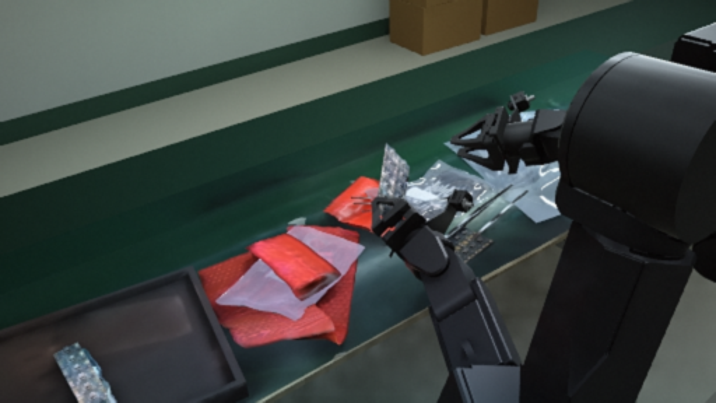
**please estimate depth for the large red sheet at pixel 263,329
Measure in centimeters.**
92.5

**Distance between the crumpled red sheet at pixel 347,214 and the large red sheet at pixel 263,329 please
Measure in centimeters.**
34.4

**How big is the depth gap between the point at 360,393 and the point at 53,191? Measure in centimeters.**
44.2

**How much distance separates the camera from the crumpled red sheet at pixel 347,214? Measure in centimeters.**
120.1

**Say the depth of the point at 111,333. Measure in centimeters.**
95.9

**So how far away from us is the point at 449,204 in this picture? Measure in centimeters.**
90.7

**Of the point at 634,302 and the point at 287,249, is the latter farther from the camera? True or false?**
true

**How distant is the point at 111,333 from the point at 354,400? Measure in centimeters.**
97.8

